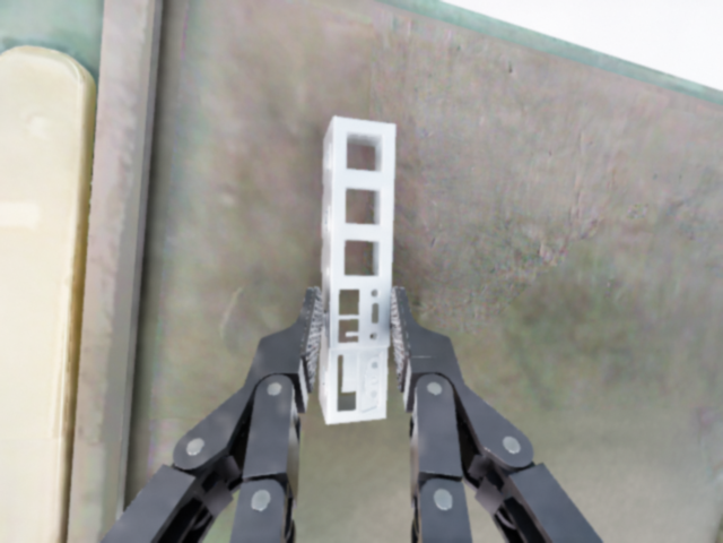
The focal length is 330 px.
I need to know which of the point at (86,413) and the point at (685,462) is farther from the camera.
the point at (685,462)

How distant is the point at (86,413) from the point at (373,9)?
248 millimetres

For this image, is the point at (505,470) less than 180 millimetres away from the camera? Write 1 for yes and 0 for no.
1

What distance is the point at (464,61) from the camera at?
189 millimetres

How far is the point at (693,338) from where the picture was taken?
240 millimetres

Which is more close to camera, the point at (485,425) or the point at (373,9)?
the point at (485,425)

What's the 3D distance the point at (685,462) to the point at (464,61)?
327 millimetres

